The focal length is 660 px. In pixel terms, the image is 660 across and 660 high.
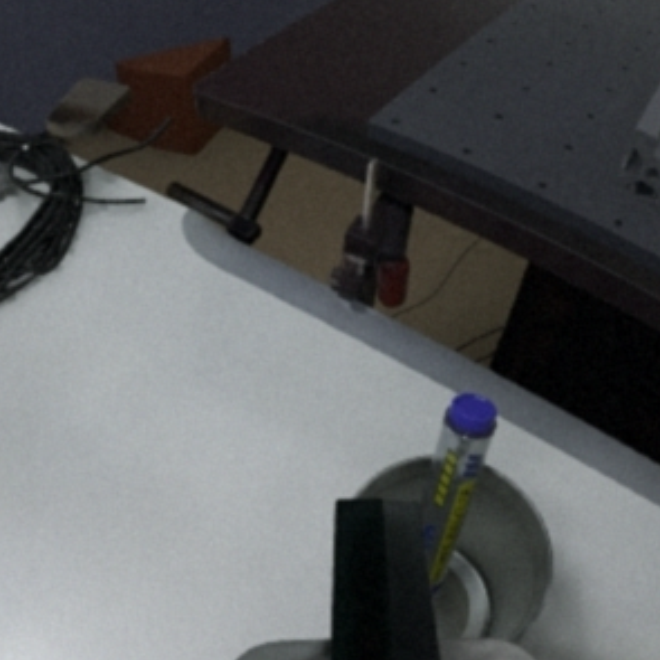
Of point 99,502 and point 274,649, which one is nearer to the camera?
point 274,649

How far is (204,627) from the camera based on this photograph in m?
0.30

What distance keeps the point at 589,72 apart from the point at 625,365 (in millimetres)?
324

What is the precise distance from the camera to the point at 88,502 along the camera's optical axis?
337 mm

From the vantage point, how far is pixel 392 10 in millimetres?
534

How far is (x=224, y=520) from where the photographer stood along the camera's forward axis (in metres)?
0.33

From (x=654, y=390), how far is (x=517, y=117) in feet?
1.25

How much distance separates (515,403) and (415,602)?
328mm

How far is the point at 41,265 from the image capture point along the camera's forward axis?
430 mm

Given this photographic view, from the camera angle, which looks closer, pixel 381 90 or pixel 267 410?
pixel 267 410

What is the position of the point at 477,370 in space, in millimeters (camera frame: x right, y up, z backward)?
(92, -24, -403)

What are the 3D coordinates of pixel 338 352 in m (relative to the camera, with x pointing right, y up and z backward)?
(0.005, -0.014, -0.399)

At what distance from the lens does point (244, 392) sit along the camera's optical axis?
38.1 centimetres

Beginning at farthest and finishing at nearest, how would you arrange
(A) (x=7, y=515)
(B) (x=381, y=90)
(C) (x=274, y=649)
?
(B) (x=381, y=90)
(A) (x=7, y=515)
(C) (x=274, y=649)

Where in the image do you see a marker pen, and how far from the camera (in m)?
(462,439), 0.223 m

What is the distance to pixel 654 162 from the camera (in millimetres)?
348

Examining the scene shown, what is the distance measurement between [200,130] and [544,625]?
1539mm

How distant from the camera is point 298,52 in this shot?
48.2 centimetres
